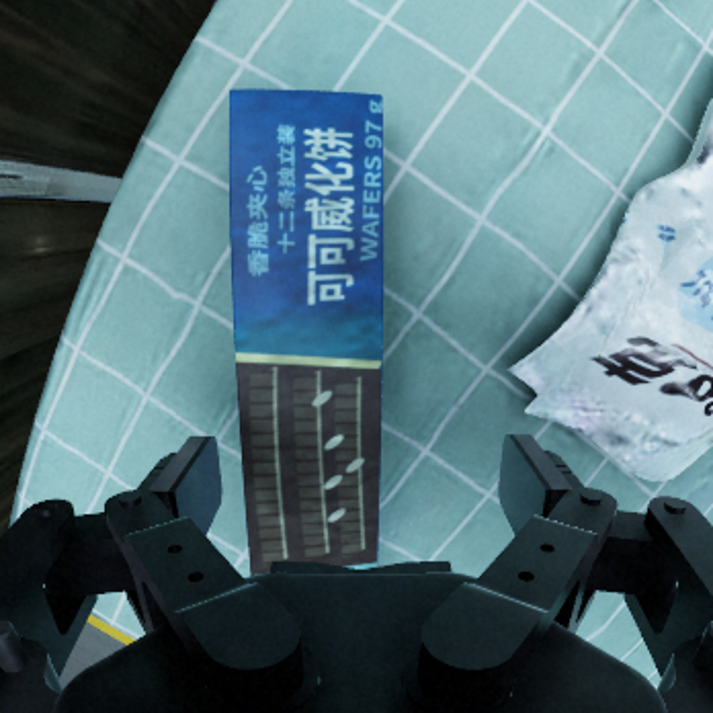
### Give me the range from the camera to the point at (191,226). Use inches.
About 8.0 inches

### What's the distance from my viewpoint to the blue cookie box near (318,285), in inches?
About 6.5 inches

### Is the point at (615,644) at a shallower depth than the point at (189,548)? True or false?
False

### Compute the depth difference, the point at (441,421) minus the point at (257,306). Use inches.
About 2.3 inches

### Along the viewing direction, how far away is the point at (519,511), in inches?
About 5.0 inches

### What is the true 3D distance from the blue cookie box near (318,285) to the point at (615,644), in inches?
About 10.5 inches

